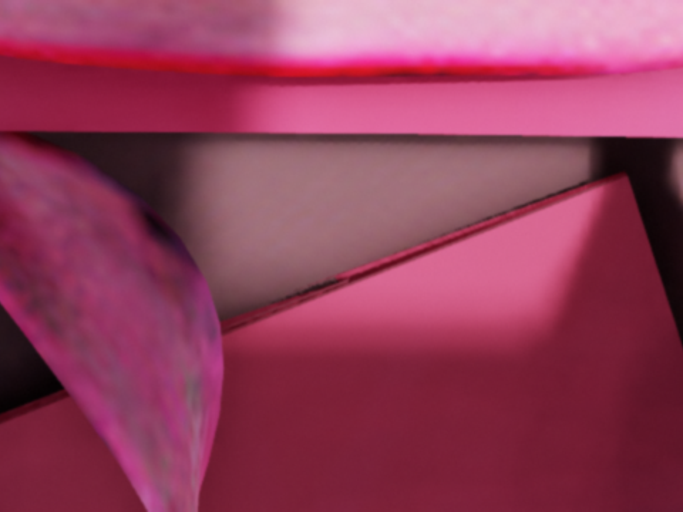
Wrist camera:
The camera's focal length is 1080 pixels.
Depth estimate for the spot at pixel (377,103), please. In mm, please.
74
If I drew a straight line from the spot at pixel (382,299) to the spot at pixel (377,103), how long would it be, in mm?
46
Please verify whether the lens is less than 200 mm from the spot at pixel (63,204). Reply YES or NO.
YES
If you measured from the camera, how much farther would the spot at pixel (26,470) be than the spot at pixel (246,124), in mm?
50
